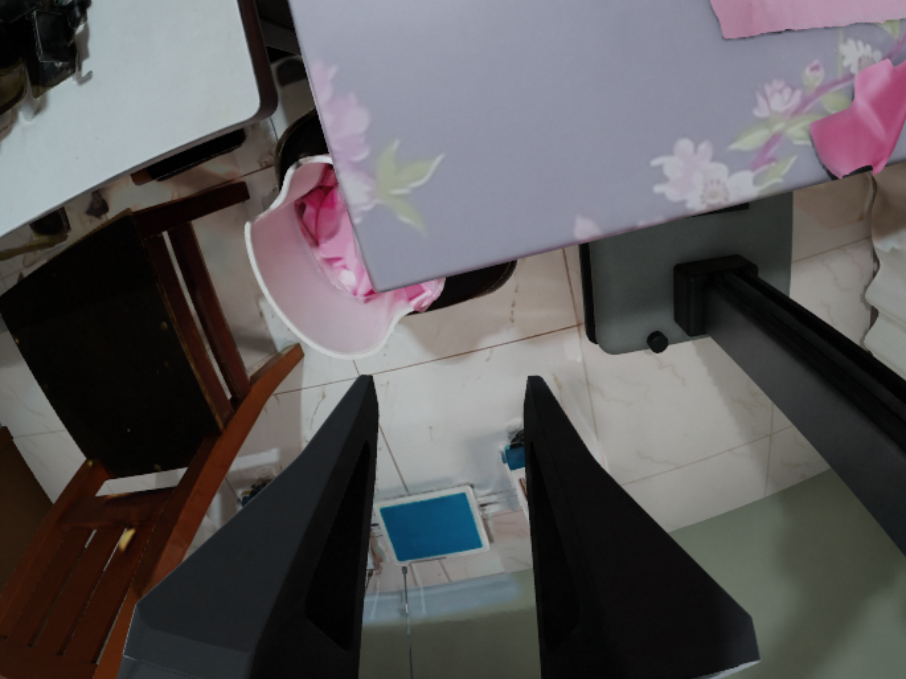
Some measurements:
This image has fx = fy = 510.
Relative to the gripper, the pale pink scrap bin at pixel (267, 249) is on the left.
Between the spot at pixel (117, 89) and the crumpled pink scrap at pixel (870, 114), my fingertips are closest to the crumpled pink scrap at pixel (870, 114).
The spot at pixel (523, 246) lies to the gripper's right.
The forward offset of the pale pink scrap bin at pixel (267, 249) from the gripper's fingertips along the gripper's axis is 29.4 cm.
In the gripper's forward direction, the gap from the tips to the spot at pixel (523, 246) measures 6.3 cm.
